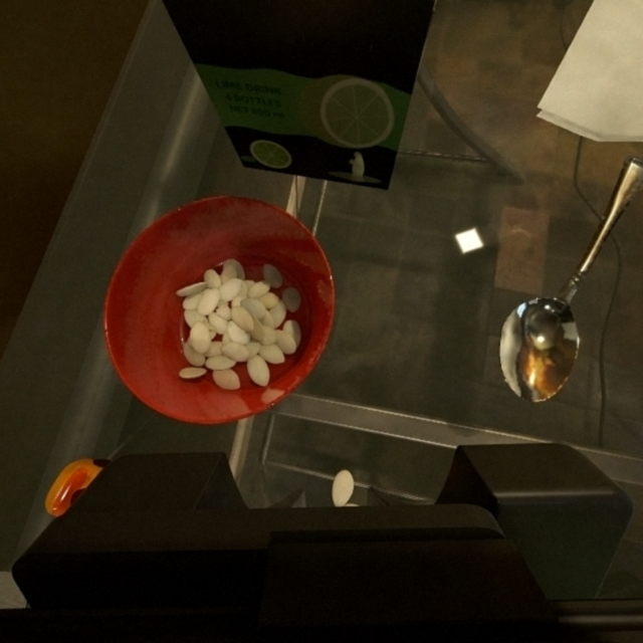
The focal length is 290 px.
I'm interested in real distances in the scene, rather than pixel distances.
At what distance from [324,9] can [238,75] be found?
0.178 ft

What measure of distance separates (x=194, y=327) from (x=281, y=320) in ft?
0.182

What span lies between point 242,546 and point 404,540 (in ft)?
0.064

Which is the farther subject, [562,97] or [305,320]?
[562,97]

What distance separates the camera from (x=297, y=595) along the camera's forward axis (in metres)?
0.031

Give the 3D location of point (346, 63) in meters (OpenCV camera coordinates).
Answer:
(0.011, -0.115, 0.131)

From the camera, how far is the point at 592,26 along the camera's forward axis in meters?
0.223

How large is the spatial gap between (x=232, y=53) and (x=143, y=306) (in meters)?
0.136

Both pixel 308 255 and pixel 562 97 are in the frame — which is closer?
pixel 308 255

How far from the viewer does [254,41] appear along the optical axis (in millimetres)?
130

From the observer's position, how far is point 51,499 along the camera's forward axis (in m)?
0.159

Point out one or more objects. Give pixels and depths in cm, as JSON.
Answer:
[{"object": "red bowl", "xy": [204, 243], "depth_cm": 18.4}, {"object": "pumpkin seed", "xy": [197, 342], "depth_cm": 18.5}, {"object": "silver spoon", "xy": [532, 341], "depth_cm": 18.0}]

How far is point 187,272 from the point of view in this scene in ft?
0.629

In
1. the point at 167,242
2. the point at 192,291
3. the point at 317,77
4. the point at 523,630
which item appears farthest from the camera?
the point at 192,291

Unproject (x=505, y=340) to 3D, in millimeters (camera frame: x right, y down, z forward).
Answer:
(107, 11, 171)

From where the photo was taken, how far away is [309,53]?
0.130m

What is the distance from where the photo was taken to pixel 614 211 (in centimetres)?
18.7

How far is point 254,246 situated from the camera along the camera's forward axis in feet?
0.634
